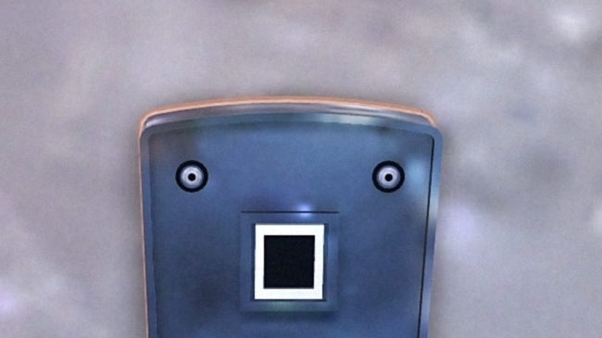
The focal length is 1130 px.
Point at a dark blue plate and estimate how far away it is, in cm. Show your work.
Position in the image: (247, 245)
Edges: (146, 325), (427, 325)
Size in the image = 427 − 146 = 281 px
True size ≈ 5.6 cm
Depth = focal length × true size ÷ size in the image = 1130 × 5.6 ÷ 281 = 22.5 cm
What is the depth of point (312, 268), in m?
0.22
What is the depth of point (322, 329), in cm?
22.5
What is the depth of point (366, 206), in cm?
22.0
